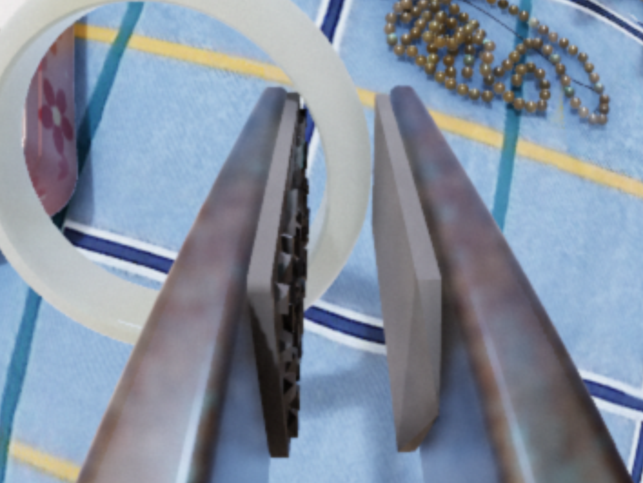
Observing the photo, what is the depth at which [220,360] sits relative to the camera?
0.036 m

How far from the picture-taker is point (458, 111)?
0.666 feet

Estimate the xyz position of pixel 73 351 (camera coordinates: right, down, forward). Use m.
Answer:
(-0.087, 0.040, 0.181)

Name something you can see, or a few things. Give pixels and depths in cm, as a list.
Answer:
- brown bead necklace [464,35]: 20.5 cm
- pale jade bangle [278,37]: 7.2 cm

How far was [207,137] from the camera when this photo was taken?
19.6cm

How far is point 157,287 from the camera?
186 millimetres

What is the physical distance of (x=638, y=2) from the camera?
219 mm

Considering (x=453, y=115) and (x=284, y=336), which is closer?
(x=284, y=336)

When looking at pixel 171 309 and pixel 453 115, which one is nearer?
pixel 171 309

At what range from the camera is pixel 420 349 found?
0.046 metres

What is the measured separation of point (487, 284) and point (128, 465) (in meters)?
0.029

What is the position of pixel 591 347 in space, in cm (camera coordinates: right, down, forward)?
(10.1, 4.1, 19.0)

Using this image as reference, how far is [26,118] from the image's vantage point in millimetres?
152

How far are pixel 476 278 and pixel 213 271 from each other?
0.021 meters

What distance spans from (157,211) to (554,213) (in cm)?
14.7

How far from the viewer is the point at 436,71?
205 millimetres

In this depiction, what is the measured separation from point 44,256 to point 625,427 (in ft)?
0.670
